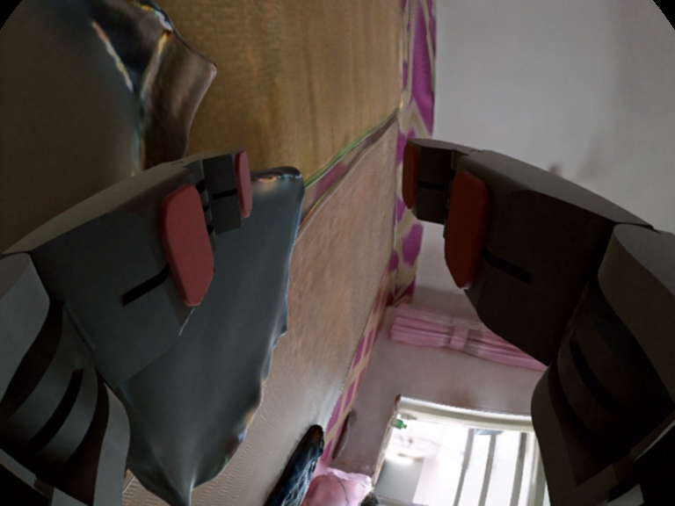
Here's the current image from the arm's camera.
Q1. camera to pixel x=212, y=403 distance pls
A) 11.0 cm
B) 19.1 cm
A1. B) 19.1 cm

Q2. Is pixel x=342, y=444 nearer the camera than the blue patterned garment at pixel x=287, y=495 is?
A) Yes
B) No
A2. B) No

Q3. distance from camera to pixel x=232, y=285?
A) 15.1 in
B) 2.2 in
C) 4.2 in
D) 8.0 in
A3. D) 8.0 in

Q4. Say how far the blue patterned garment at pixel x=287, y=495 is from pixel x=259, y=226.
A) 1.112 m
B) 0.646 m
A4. B) 0.646 m

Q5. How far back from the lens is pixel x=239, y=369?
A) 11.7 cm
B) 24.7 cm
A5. B) 24.7 cm

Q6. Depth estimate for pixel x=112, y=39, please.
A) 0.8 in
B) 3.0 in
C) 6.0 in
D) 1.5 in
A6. B) 3.0 in

